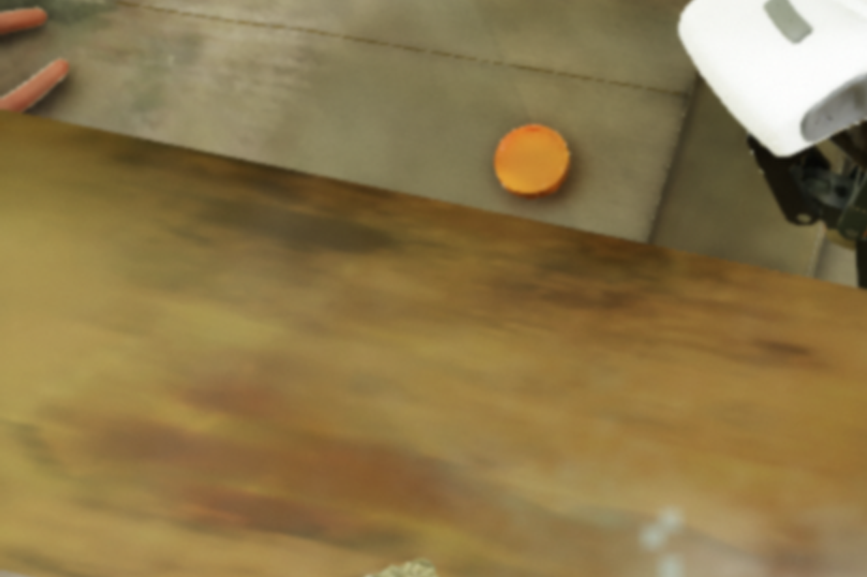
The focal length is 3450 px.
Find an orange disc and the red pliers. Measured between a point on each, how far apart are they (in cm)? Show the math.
Orange disc: at (537, 146), depth ≈ 145.4 cm
Red pliers: at (35, 91), depth ≈ 148.7 cm
Offset across the image ≈ 21.9 cm
Depth offset = 148.7 - 145.4 = 3.3 cm
Total distance = sqrt(offset across the image^2 + depth offset^2) = sqrt(21.9^2 + 3.3^2) = 22.1 cm
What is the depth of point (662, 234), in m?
1.432
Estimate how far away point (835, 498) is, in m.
1.124
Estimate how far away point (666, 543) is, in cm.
108.4
